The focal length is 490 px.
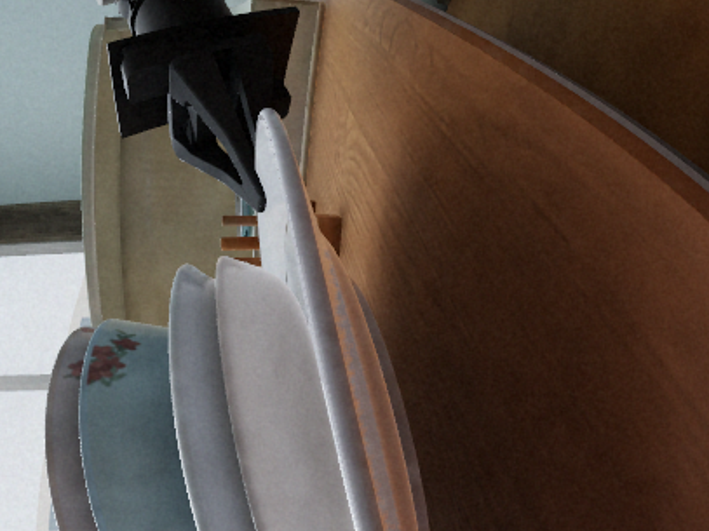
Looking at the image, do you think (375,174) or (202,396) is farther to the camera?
(375,174)

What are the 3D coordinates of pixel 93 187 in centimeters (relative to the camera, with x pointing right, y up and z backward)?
(-32.1, 10.1, -54.2)

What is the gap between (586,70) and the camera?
1181 millimetres

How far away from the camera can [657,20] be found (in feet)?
3.004

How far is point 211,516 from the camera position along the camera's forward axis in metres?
0.096

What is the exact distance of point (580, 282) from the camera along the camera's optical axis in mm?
113

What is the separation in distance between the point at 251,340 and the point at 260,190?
0.337ft

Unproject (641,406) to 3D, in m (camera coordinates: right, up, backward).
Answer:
(0.062, -0.030, -0.091)

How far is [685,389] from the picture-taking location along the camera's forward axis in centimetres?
8.0

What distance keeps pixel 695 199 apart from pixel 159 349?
0.492 feet

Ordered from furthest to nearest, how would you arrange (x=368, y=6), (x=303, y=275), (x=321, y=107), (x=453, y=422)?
(x=321, y=107) → (x=368, y=6) → (x=453, y=422) → (x=303, y=275)

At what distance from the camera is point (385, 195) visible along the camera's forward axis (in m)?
0.260

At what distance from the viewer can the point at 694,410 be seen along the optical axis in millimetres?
77

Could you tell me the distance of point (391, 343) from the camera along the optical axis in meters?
0.250

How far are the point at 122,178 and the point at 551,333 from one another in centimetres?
70.3

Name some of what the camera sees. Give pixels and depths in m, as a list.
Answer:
- pale blue-grey dish (187, 335): 0.120 m

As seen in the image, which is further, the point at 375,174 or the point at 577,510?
the point at 375,174

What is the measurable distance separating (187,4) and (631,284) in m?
0.254
